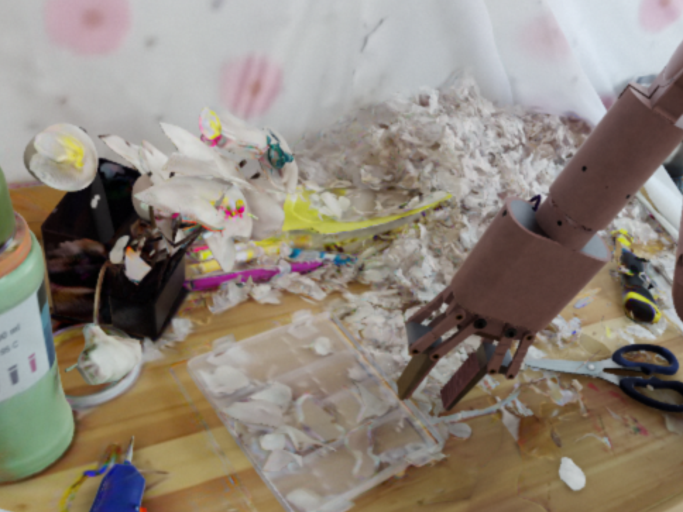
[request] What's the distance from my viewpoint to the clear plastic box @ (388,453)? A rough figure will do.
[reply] 55 cm
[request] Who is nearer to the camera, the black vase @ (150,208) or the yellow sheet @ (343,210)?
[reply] The black vase
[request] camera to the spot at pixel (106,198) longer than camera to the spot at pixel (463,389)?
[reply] Yep
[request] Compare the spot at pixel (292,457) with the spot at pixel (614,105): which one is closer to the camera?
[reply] The spot at pixel (614,105)
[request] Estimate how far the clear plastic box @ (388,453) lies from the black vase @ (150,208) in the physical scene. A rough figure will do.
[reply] 27 cm
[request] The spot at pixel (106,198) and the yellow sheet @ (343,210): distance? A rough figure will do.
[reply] 24 cm
